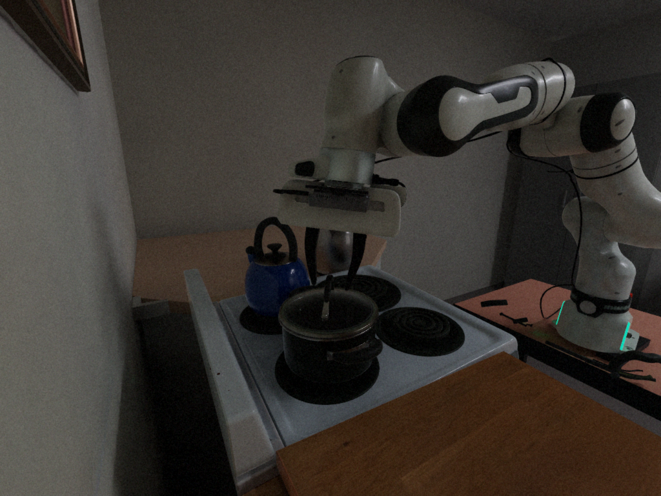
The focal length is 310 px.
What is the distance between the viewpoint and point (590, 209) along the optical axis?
78.1cm

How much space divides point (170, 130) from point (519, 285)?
179.5 centimetres

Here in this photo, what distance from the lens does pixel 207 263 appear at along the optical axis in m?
1.196

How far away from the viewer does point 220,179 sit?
172.5 centimetres

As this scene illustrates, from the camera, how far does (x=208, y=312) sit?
56.1 cm

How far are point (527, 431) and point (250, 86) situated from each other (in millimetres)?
1858

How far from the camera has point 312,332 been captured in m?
0.472

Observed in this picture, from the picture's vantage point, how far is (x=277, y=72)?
1.753 m

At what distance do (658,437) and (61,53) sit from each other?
2.817 ft

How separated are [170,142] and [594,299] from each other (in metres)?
1.816

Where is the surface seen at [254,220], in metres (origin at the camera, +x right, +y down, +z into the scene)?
(-0.469, -0.168, 1.877)

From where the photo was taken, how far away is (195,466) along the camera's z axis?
1.031 meters

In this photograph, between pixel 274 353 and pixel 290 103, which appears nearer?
pixel 274 353

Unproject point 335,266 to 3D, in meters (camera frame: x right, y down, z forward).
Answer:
(0.016, 0.062, 1.028)

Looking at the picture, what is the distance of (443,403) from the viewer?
45.5cm

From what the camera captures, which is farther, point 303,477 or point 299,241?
point 299,241

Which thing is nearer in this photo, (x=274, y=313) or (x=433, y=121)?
(x=433, y=121)
